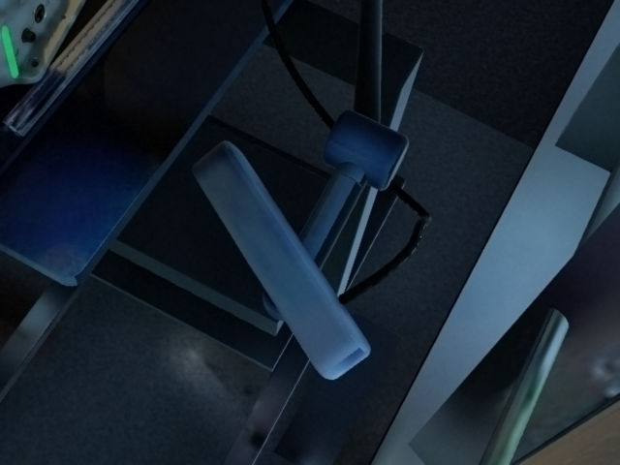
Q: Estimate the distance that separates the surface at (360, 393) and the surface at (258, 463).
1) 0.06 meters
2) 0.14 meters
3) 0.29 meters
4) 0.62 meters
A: 3
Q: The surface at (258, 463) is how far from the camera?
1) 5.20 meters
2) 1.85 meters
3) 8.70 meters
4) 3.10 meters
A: 2
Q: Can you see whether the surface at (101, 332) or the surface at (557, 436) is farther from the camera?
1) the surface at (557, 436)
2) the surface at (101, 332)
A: 2
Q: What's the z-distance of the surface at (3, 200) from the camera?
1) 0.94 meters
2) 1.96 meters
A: 1
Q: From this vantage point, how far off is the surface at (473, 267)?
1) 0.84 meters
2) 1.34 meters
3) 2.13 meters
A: 3
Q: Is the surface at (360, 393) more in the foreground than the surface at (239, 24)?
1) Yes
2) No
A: 2
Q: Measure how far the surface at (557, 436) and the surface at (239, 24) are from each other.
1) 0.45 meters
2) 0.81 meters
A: 2
